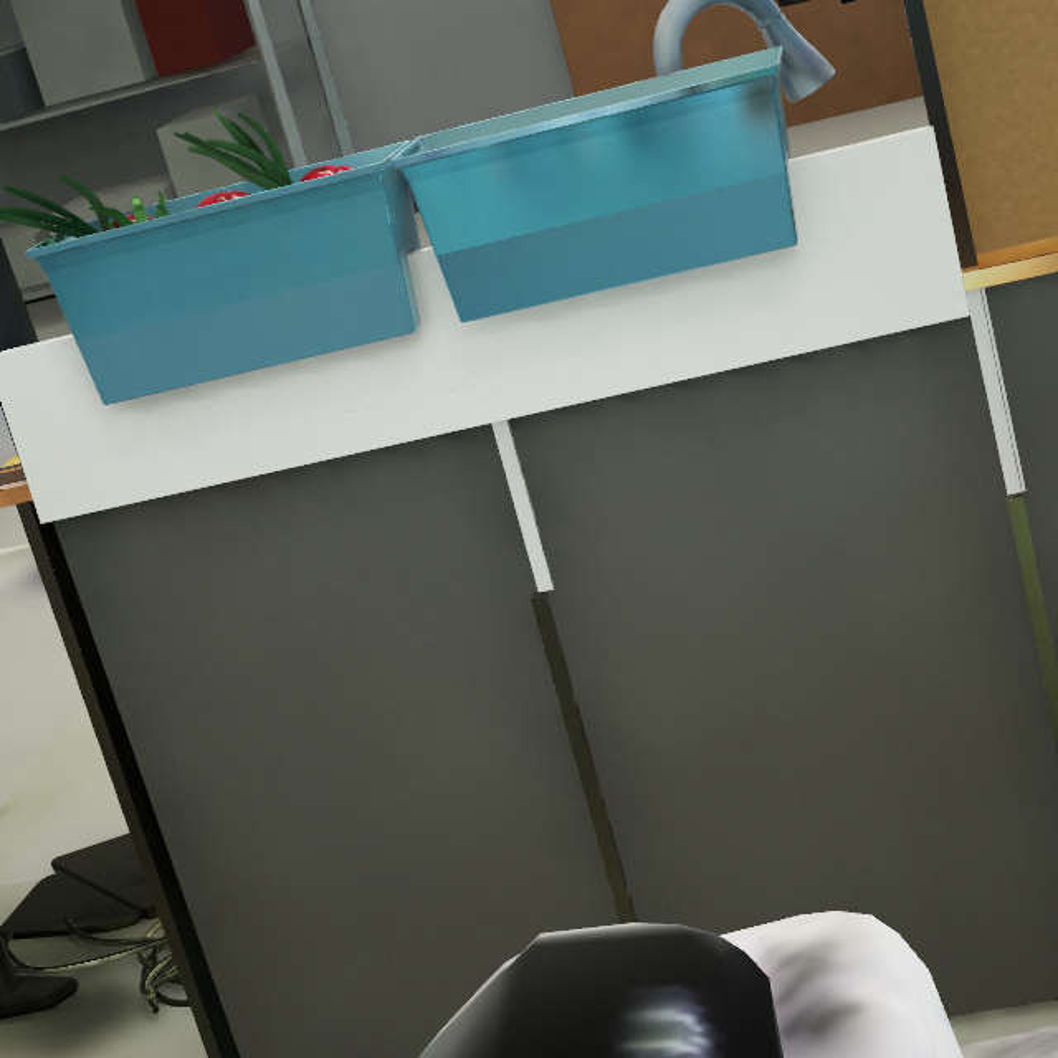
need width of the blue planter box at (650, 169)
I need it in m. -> 0.12 metres.
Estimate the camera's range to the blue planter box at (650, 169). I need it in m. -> 1.47 metres.
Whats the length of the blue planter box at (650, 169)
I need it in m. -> 0.24 metres.
